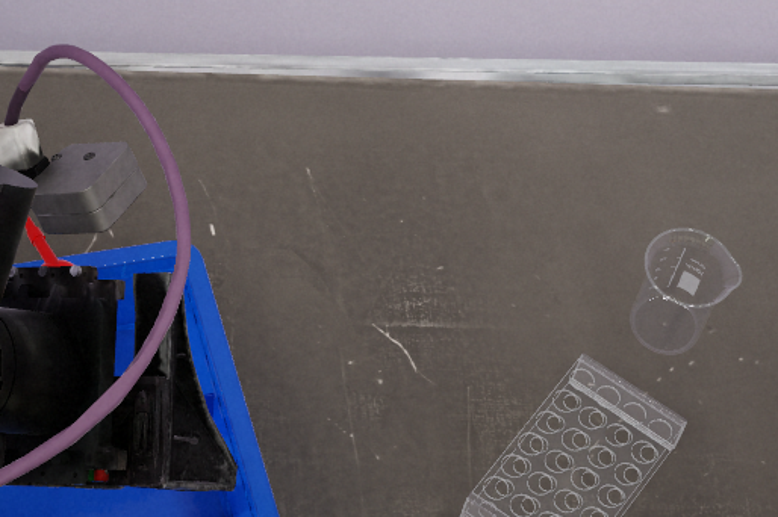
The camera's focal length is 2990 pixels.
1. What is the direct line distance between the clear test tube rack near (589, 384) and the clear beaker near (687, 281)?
approximately 10 cm
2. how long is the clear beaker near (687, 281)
approximately 8 cm
